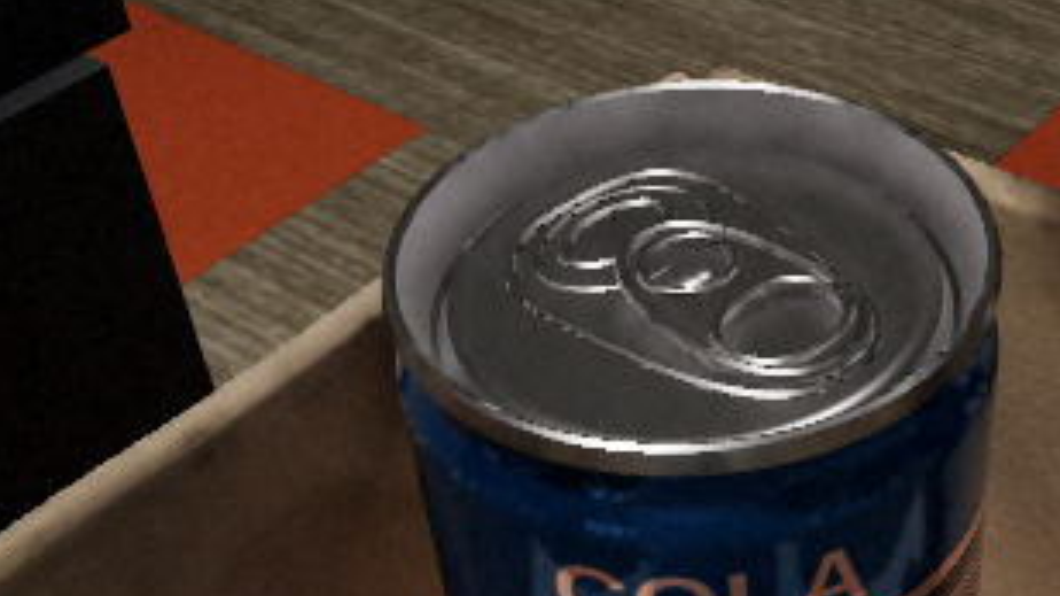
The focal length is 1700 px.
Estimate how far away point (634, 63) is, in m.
1.787
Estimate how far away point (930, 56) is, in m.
1.785
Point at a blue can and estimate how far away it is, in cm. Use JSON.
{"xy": [703, 449], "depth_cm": 12.4}
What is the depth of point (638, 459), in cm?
12.4
